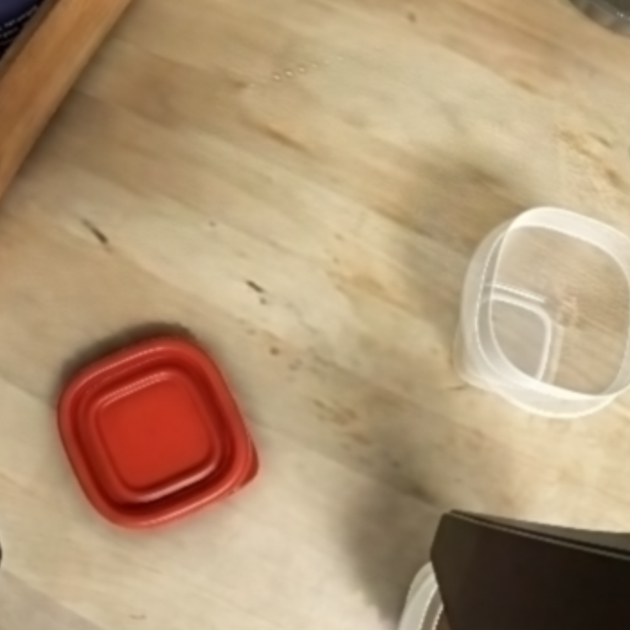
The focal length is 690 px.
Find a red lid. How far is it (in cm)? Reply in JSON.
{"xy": [180, 411], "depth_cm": 25.5}
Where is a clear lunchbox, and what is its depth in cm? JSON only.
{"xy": [573, 312], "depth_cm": 25.8}
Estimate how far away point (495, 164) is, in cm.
29.6
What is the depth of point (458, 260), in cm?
28.0
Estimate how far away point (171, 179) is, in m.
0.295
